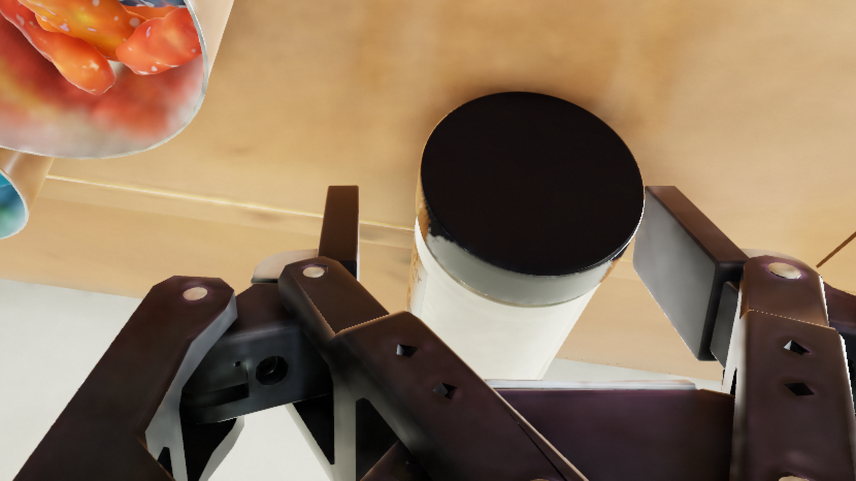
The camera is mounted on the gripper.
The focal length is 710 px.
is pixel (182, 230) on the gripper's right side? No.
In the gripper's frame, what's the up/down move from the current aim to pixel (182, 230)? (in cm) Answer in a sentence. Relative to where the jaws point in the wrist view, pixel (182, 230) is 3.0 cm down.
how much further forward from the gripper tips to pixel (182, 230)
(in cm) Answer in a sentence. Moving straight along its axis, the tool tip reaches the level of pixel (182, 230) after 5.0 cm.
